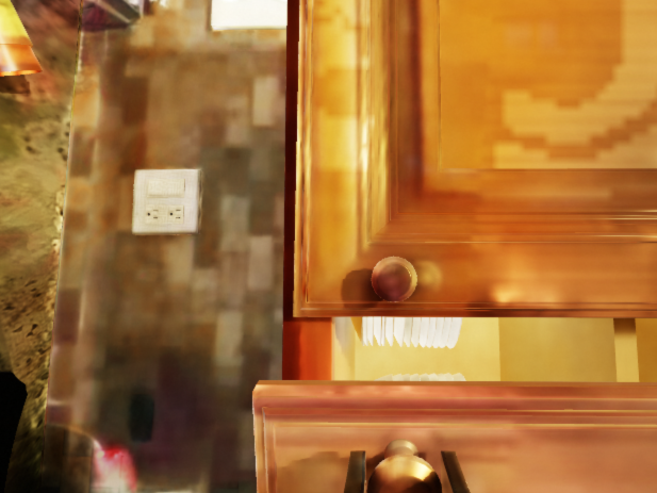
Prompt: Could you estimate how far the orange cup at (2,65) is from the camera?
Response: The orange cup at (2,65) is at a depth of 0.558 meters.

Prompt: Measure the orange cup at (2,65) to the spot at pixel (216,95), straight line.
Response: The spot at pixel (216,95) lies at a distance from the orange cup at (2,65) of about 0.288 meters.

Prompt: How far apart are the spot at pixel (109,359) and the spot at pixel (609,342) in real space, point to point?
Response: The distance separating the spot at pixel (109,359) and the spot at pixel (609,342) is roughly 0.758 meters.

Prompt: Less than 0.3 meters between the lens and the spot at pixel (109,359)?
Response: No.

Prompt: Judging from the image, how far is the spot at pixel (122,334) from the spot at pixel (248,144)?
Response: Measured point to point, the spot at pixel (122,334) and the spot at pixel (248,144) are 0.403 meters apart.

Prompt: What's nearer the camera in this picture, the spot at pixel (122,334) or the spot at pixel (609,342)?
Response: For the spot at pixel (122,334) versus the spot at pixel (609,342), closer to the camera is the spot at pixel (609,342).

